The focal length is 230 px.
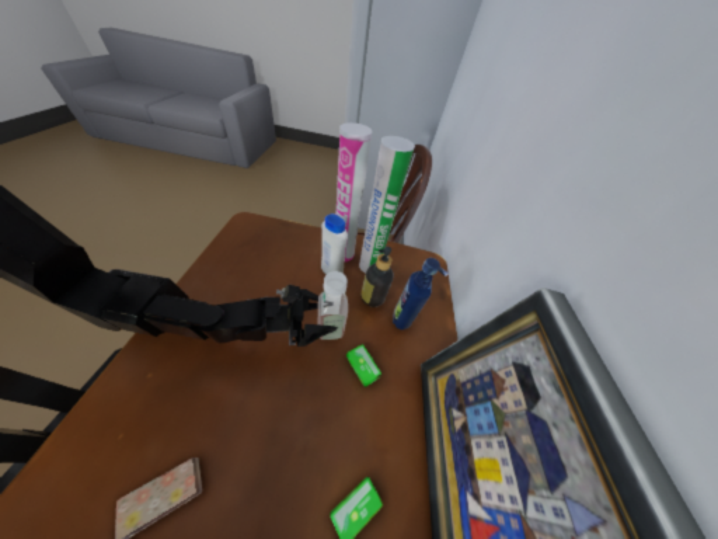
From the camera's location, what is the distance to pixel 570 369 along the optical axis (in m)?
0.257

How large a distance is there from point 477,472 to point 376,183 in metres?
0.557

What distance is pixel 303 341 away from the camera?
47.8cm

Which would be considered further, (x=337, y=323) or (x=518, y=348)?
(x=337, y=323)

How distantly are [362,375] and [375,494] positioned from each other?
19.7 cm

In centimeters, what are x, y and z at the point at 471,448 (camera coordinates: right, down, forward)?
(18.6, 29.4, 37.8)

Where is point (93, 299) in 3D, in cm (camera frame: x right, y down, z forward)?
(-51.9, 5.9, 44.8)

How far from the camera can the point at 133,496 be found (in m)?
0.366

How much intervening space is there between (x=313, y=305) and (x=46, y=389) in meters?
0.603

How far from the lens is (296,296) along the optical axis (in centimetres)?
42.3

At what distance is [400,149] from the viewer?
450mm

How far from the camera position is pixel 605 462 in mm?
211

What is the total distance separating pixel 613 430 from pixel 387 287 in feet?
1.424

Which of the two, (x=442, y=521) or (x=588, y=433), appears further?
(x=442, y=521)

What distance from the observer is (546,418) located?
11.10 inches

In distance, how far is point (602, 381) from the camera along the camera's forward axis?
240 mm

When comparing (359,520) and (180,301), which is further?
(180,301)
